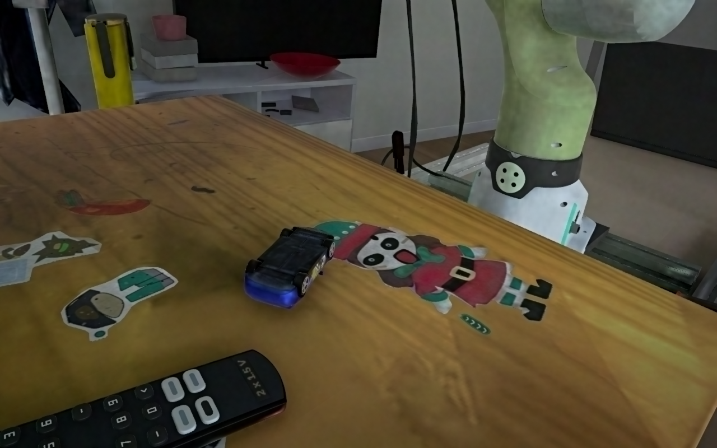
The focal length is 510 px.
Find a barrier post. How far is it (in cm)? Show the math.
Position in the image: (113, 58)
Opposite edges: (90, 63), (134, 55)
Apparent size = √((134 − 90)² + (63 − 55)²) = 45 px
True size ≈ 7.5 cm
Distance from the camera = focal length × true size / apparent size = 510 × 7.5 / 45 = 85.0 cm
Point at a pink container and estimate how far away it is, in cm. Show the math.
Position in the image: (165, 28)
Opposite edges: (153, 27), (185, 27)
Apparent size = 185 − 153 = 32 px
True size ≈ 12.5 cm
Distance from the camera = focal length × true size / apparent size = 510 × 12.5 / 32 = 199.2 cm
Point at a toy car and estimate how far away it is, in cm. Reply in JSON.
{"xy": [283, 273], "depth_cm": 27.1}
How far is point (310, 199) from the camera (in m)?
0.407
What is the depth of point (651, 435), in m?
0.223
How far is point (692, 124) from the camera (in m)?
1.194
